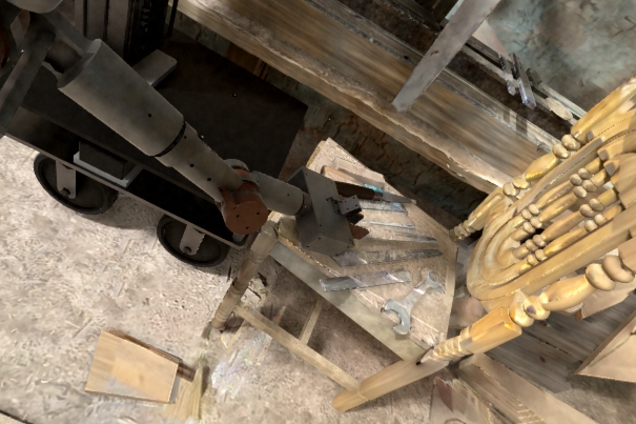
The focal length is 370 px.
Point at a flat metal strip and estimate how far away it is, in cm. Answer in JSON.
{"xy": [386, 207], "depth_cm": 84.3}
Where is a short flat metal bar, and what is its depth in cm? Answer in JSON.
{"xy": [364, 278], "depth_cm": 68.3}
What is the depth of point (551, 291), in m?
0.497
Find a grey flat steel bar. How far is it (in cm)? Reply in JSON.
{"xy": [448, 49], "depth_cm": 71.1}
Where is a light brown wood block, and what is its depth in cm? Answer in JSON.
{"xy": [157, 372], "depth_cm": 79.2}
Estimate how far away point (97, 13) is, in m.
0.674
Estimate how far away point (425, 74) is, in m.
0.754
